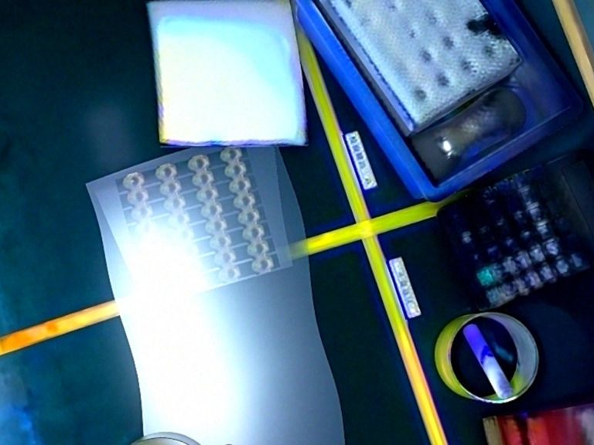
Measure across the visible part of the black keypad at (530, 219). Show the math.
Physical size ≈ 11.4 cm
Opposite edges: (512, 176), (557, 283)
Apparent size = √((557 - 512)² + (283 - 176)²) = 116 px
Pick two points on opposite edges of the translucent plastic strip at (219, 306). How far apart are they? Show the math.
Physical size ≈ 19.1 cm
Opposite edges: (124, 329), (310, 286)
Apparent size = √((310 - 124)² + (329 - 286)²) = 191 px
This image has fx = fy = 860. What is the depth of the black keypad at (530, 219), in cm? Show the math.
Depth = focal length · physical size / apparent size = 860 · 11.4 / 116 = 84.5 cm
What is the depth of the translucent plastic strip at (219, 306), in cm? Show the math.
Depth = focal length · physical size / apparent size = 860 · 19.1 / 191 = 86.0 cm
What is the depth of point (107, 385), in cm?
84.9
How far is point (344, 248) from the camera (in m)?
0.86
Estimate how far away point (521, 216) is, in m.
0.85
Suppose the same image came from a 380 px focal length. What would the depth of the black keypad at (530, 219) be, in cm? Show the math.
Depth = focal length · physical size / apparent size = 380 · 11.4 / 116 = 37.3 cm
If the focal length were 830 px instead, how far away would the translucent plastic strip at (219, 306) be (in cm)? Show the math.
Depth = focal length · physical size / apparent size = 830 · 19.1 / 191 = 83.0 cm
